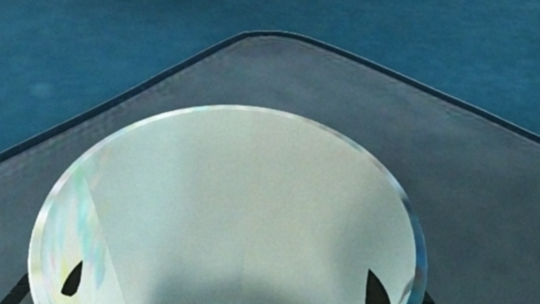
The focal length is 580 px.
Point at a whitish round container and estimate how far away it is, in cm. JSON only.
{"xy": [207, 232], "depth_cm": 17.2}
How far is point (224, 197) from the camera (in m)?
0.165
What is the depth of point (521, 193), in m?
0.285
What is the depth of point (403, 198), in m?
0.126
